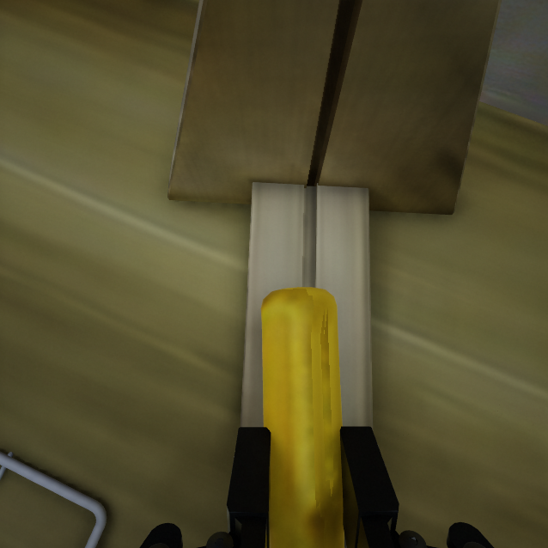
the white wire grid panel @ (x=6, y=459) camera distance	15.9 cm.
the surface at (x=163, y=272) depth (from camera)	18.0 cm.
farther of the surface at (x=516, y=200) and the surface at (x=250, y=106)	The surface at (x=516, y=200).
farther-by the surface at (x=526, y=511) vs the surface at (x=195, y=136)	2.9 cm.
